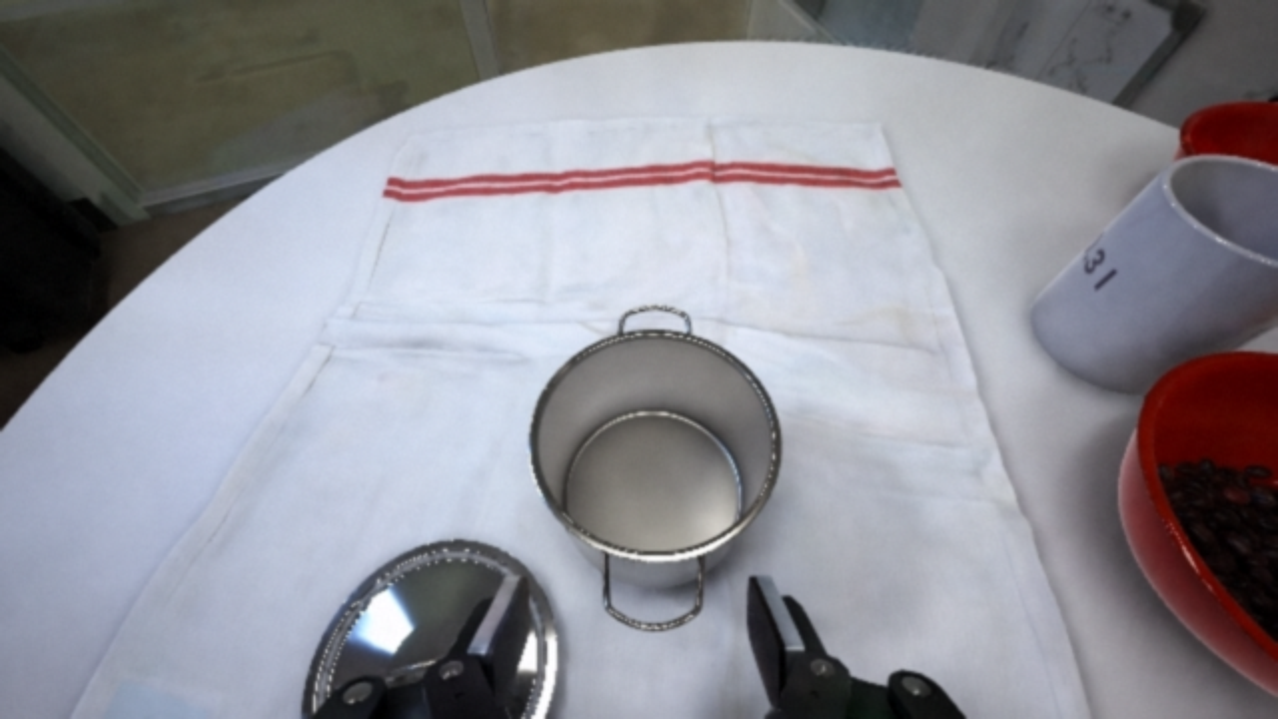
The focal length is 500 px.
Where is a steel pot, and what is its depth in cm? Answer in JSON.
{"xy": [632, 504], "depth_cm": 24.1}
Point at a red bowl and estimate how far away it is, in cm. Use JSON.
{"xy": [1245, 424], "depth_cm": 24.0}
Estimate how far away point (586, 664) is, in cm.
20.6
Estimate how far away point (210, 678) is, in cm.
20.3
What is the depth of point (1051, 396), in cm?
27.9
